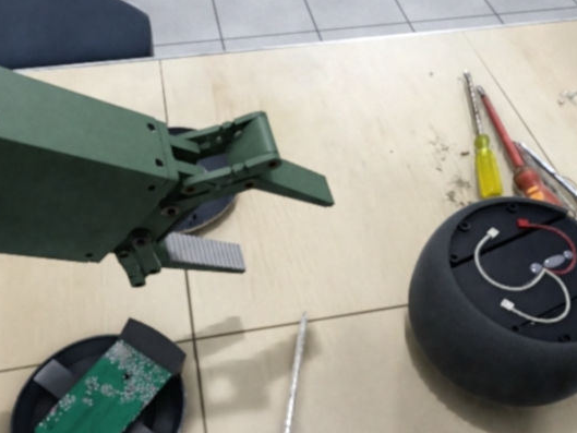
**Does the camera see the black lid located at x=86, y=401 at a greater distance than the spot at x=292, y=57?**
no

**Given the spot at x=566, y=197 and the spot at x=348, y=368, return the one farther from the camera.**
spot at x=566, y=197

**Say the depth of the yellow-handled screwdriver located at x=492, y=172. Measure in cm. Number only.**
58.6

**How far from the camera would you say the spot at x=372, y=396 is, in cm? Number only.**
44.6

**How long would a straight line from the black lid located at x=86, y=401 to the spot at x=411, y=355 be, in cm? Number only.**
26.4

